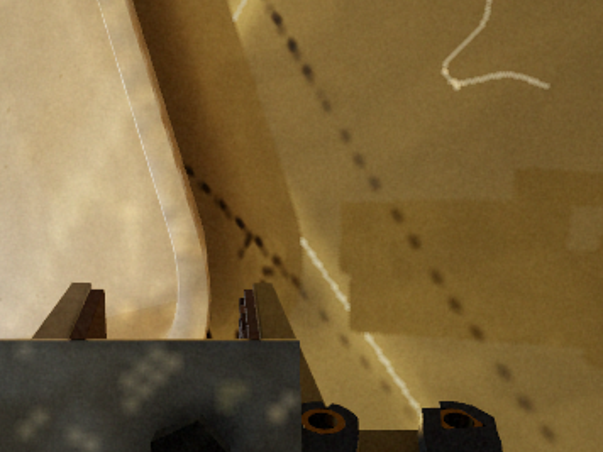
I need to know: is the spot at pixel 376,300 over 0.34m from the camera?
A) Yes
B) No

B

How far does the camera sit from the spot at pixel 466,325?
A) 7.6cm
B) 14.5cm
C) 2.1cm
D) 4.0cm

B

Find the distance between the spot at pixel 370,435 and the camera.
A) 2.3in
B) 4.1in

B

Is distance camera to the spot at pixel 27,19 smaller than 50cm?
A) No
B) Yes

B

